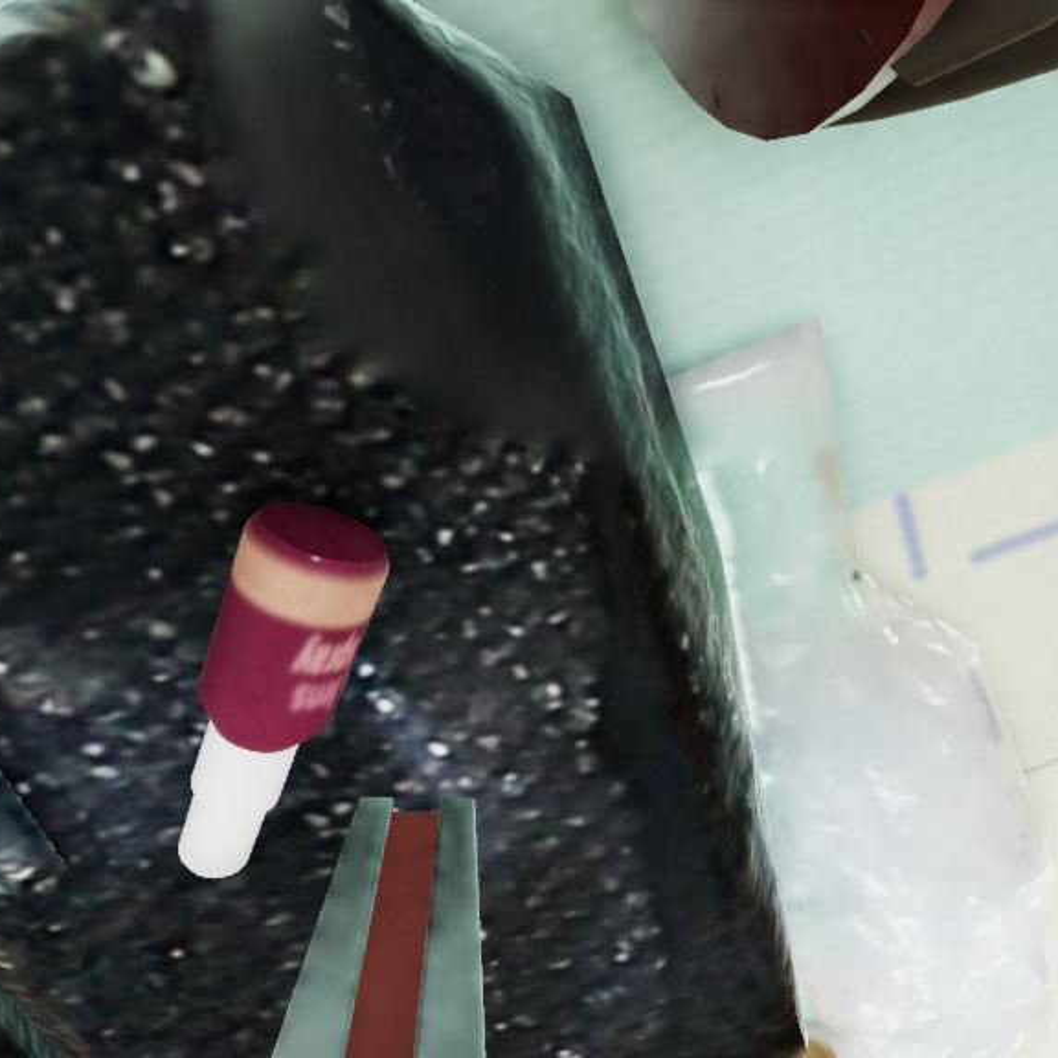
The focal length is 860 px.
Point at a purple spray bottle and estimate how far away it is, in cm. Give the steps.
Position in the image: (318, 619)
Endpoints: (249, 750), (329, 509)
Size in the image = √((329 - 249)² + (750 - 509)²) = 254 px
Physical size ≈ 5.3 cm
Distance from the camera = focal length × physical size / size in the image = 860 × 5.3 / 254 = 17.9 cm
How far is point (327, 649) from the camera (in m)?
0.17
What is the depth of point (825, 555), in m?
0.25
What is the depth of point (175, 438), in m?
0.19
